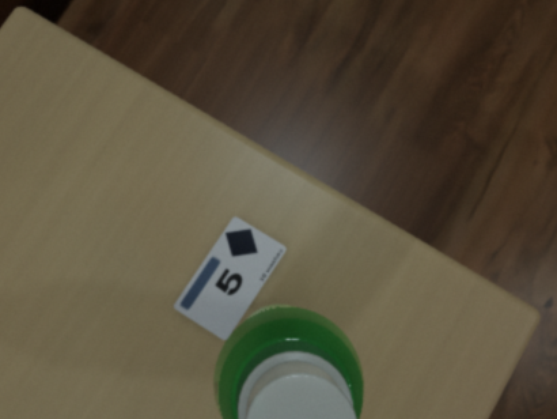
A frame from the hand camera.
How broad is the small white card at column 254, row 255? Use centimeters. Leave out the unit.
4.9
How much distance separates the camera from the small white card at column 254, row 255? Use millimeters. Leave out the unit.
327
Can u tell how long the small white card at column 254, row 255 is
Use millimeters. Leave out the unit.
86
